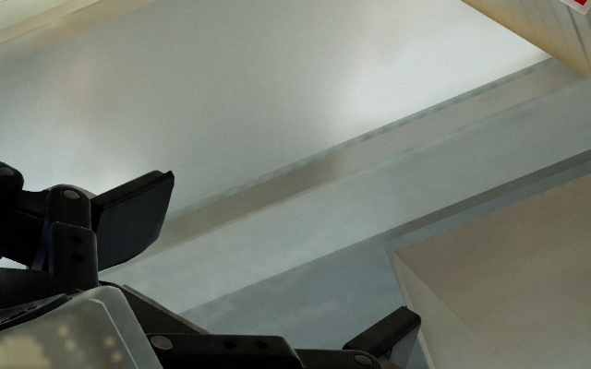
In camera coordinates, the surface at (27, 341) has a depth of 382 mm.
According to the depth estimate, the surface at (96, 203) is 567 mm from the camera.
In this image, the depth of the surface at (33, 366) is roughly 382 mm.
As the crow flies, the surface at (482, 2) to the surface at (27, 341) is 330 mm.
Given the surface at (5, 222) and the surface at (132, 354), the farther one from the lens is the surface at (5, 222).
